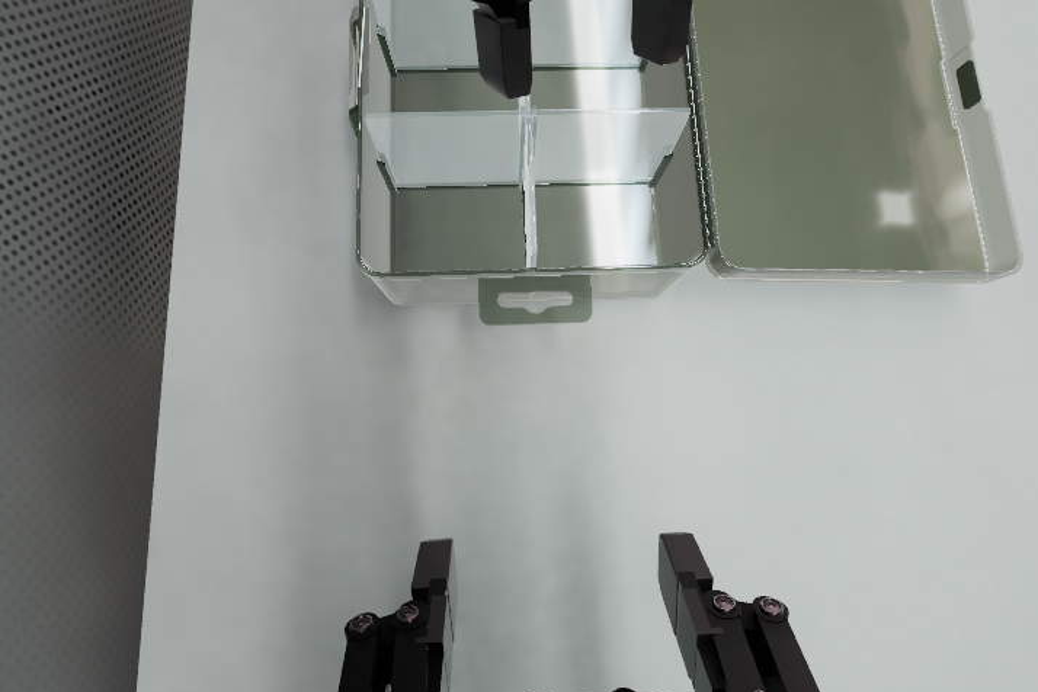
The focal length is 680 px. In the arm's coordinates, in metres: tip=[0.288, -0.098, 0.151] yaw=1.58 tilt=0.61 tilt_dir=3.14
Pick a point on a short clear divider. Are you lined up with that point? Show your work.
Short clear divider: pixel (532, 253)
Where the gripper would land, going straight down: (541, 545)
Offset right in the image ≈ -0.002 m
Offset up in the image ≈ 0.092 m
Image right, in the arm's axes = (cos(yaw), sin(yaw)) = (cos(1.58), sin(1.58)) = (-0.009, 1.000)
Image up, in the arm's axes = (-sin(yaw), cos(yaw)) = (-1.000, -0.009)
Move = offset right · image right + offset up · image up = -0.002 · (-0.009, 1.000) + 0.092 · (-1.000, -0.009) = (-0.092, -0.003) m
Goal = tip + move = (0.288, -0.098) + (-0.092, -0.003) = (0.196, -0.101) m
Distance to move = √((-0.092)² + (-0.003)²) = 0.092 m
Lined up (within 0.02 m)? 0.092 ≥ 0.02, so no
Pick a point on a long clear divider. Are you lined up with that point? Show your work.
Long clear divider: pixel (564, 156)
Where the gripper would land, going straight down: (541, 545)
Offset right in the image ≈ 0.013 m
Offset up in the image ≈ 0.142 m
Image right, in the arm's axes = (cos(yaw), sin(yaw)) = (cos(1.58), sin(1.58)) = (-0.009, 1.000)
Image up, in the arm's axes = (-sin(yaw), cos(yaw)) = (-1.000, -0.009)
Move = offset right · image right + offset up · image up = 0.013 · (-0.009, 1.000) + 0.142 · (-1.000, -0.009) = (-0.142, 0.012) m
Goal = tip + move = (0.288, -0.098) + (-0.142, 0.012) = (0.146, -0.086) m
Distance to move = √((-0.142)² + 0.012²) = 0.143 m
Lined up (within 0.02 m)? 0.143 ≥ 0.02, so no
